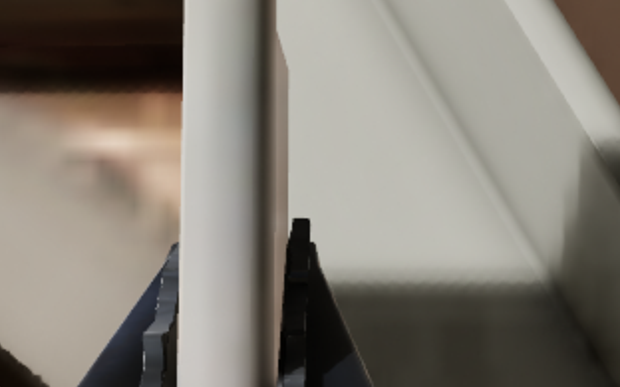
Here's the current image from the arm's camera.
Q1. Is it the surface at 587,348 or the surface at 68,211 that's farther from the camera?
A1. the surface at 587,348

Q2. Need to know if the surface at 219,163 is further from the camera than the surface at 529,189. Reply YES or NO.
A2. NO

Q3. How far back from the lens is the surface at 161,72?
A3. 16.9 cm

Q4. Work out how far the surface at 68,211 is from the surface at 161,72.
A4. 1.5 cm

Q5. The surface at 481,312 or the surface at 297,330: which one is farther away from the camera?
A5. the surface at 481,312

